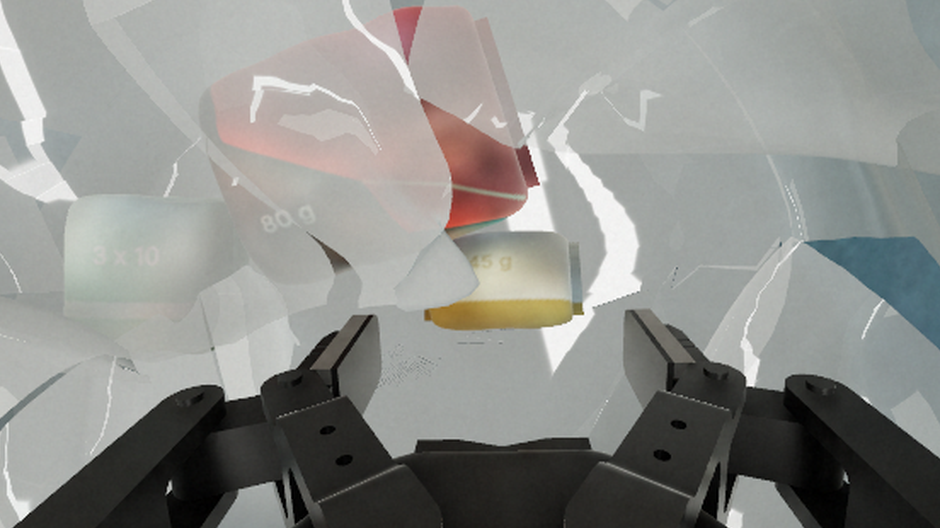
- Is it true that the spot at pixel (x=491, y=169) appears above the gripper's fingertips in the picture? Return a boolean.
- true
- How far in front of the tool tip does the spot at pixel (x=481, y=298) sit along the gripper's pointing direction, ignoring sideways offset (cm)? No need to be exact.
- 1 centimeter
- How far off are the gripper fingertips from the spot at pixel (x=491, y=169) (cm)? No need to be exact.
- 5 centimeters
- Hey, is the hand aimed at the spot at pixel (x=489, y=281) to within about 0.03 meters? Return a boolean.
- true
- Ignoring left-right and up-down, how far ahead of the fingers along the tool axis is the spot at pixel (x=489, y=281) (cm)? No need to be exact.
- 1 centimeter
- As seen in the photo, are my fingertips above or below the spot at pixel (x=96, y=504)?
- above
